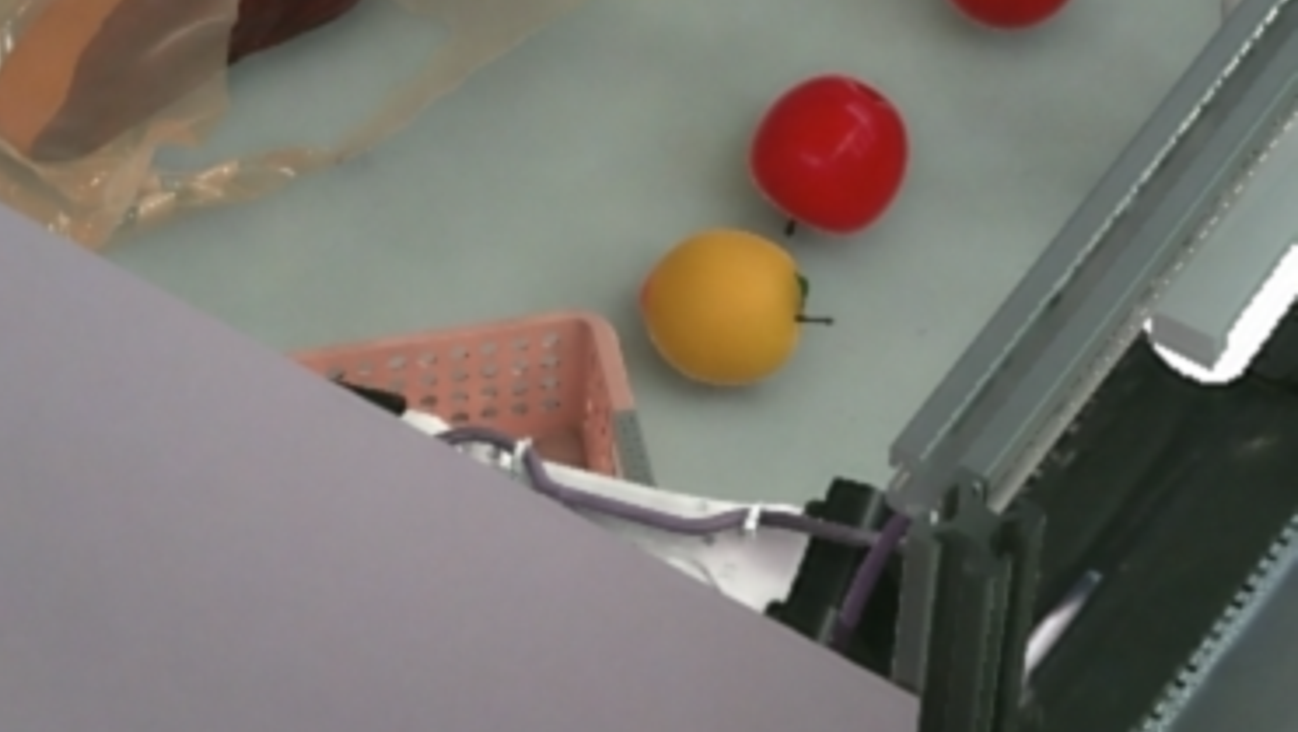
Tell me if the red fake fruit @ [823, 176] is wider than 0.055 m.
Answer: Yes
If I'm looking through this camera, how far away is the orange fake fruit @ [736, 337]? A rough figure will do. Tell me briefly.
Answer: 3.1 m from the camera.
